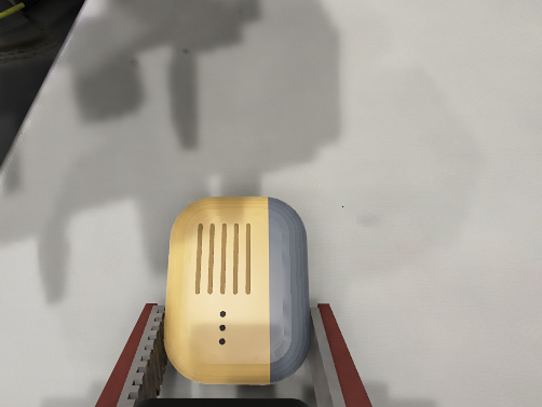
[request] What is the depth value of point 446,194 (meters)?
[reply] 0.168 metres
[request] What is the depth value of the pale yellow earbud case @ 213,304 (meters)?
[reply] 0.117 metres
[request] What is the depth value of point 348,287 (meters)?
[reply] 0.154 metres
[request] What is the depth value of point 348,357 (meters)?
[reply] 0.105 metres
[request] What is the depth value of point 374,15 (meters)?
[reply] 0.192 metres
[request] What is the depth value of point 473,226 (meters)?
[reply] 0.165 metres
